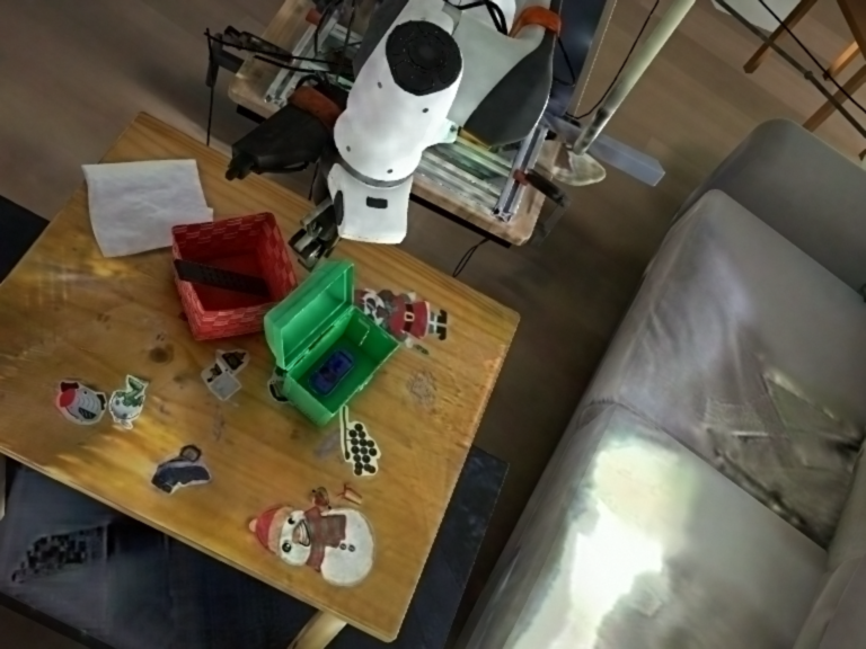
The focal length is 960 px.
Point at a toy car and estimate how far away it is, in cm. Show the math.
Position in the image: (323, 387)
Edges: (314, 391), (350, 353)
Size in the image = sqrt((350 - 314)^2 + (391 - 353)^2) = 52 px
True size ≈ 7.0 cm
Depth = focal length * true size / size in the image = 960 * 7.0 / 52 = 129.2 cm
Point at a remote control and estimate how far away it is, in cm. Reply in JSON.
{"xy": [211, 276], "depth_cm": 115.6}
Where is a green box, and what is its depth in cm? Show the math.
Position in the image: (311, 311)
Edges: (287, 295), (366, 383)
Size in the image = sqrt((366 - 287)^2 + (383 - 295)^2) = 118 px
True size ≈ 14.9 cm
Depth = focal length * true size / size in the image = 960 * 14.9 / 118 = 121.2 cm
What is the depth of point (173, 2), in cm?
265.8
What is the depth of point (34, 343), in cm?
112.5
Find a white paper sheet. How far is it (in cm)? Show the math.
Position in the image: (125, 221)
Edges: (89, 212), (202, 193)
Size in the image = sqrt((202 - 89)^2 + (212 - 193)^2) = 115 px
True size ≈ 14.9 cm
Depth = focal length * true size / size in the image = 960 * 14.9 / 115 = 124.4 cm
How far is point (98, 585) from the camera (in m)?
1.529
